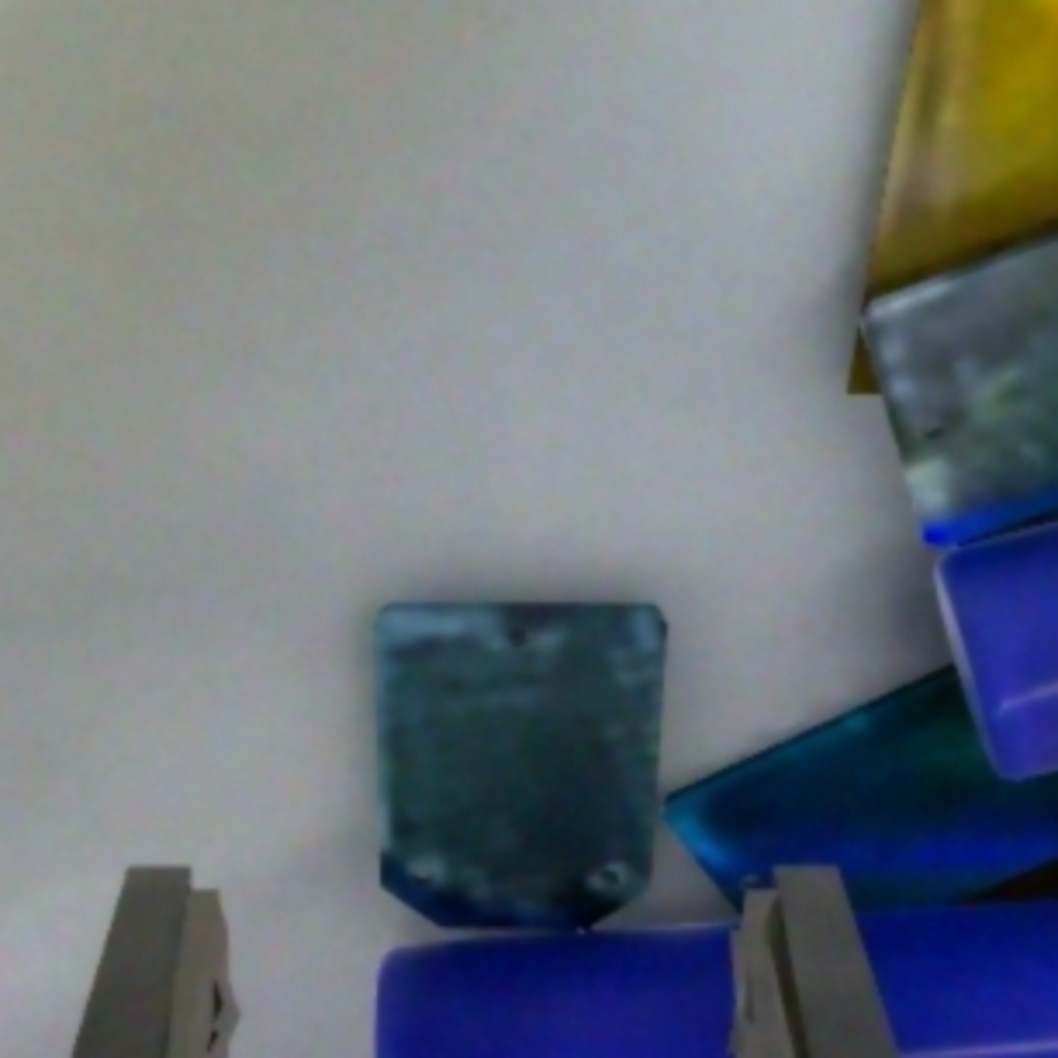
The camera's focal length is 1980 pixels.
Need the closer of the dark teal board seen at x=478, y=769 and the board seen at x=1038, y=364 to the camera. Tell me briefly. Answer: The board is closest.
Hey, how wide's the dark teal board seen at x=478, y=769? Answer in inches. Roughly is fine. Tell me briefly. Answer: Something like 1 inch.
